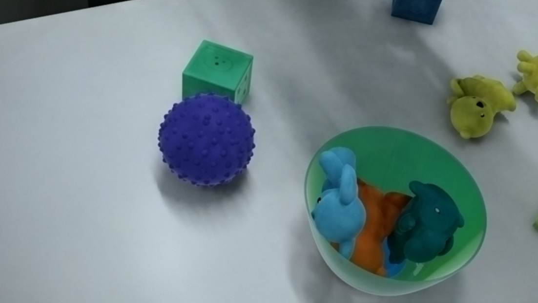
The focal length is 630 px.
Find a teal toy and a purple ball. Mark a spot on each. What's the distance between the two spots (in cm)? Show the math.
Teal toy: at (431, 217), depth ≈ 52.1 cm
Purple ball: at (199, 123), depth ≈ 53.3 cm
Difference across the image ≈ 20.8 cm
Depth difference = 53.3 - 52.1 = 1.2 cm
Distance = √(difference across the image² + depth difference²) = √(20.8² + 1.2²) = 20.8 cm
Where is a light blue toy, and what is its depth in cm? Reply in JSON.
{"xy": [343, 209], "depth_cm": 46.5}
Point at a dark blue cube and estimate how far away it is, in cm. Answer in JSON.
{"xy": [415, 2], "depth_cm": 78.4}
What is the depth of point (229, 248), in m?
0.551
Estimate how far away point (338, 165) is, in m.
0.497
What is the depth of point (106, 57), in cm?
67.8
